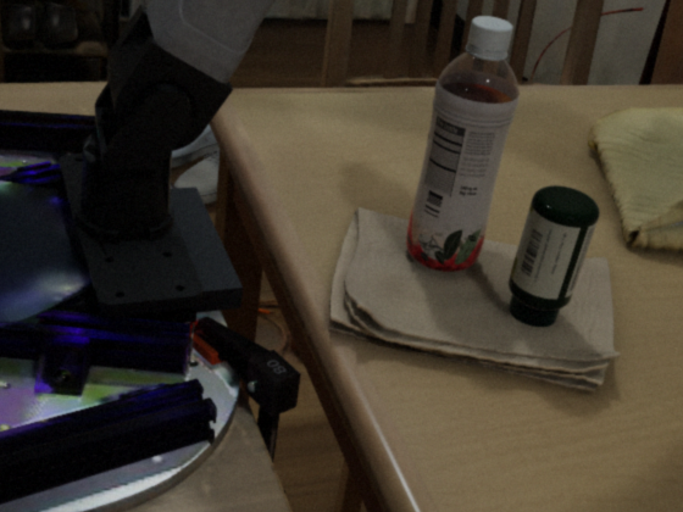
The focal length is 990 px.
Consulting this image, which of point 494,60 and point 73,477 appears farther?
point 494,60

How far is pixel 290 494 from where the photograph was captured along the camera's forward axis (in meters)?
1.634

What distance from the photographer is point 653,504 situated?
65.5cm

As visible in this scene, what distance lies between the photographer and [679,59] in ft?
4.827

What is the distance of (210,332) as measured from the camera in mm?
671

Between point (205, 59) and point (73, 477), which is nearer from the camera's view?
point (73, 477)

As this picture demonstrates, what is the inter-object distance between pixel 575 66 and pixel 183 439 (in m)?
1.304

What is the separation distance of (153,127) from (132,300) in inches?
4.45

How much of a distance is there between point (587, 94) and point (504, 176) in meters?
0.272

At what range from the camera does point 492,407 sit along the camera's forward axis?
2.334 feet

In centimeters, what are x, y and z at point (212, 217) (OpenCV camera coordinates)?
(-29.7, -8.9, 229.4)

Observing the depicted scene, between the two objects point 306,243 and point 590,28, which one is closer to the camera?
point 306,243

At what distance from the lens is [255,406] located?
1795 mm

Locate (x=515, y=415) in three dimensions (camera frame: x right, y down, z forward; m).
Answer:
(0.124, 0.113, 0.708)

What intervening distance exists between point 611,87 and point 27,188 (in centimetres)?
76.7

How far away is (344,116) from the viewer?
1.069m

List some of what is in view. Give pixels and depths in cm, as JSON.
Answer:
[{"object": "dark green bottle", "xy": [544, 288], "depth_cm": 74.6}, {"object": "drink bottle", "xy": [456, 228], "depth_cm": 79.1}, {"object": "wooden chair", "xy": [336, 78], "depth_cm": 163.1}]

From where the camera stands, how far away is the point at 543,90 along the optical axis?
1203 mm
